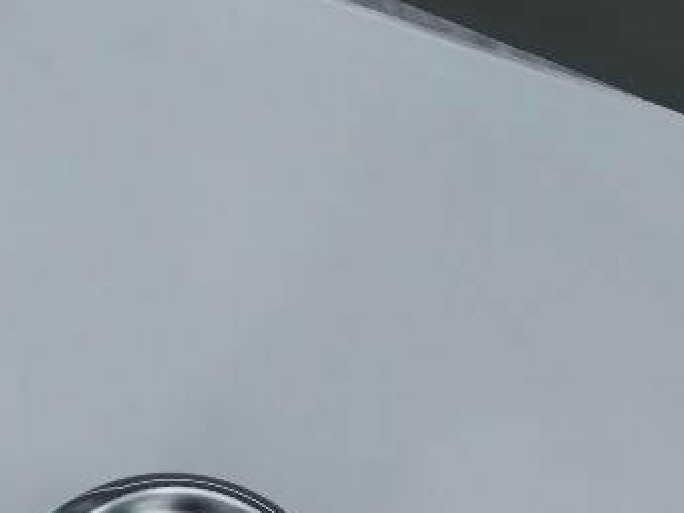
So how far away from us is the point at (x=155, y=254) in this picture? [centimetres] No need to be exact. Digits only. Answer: 28
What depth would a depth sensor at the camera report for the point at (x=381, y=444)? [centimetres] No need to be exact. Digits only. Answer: 27
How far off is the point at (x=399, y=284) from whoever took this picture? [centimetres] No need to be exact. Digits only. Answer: 29
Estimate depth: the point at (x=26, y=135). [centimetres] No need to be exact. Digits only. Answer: 29
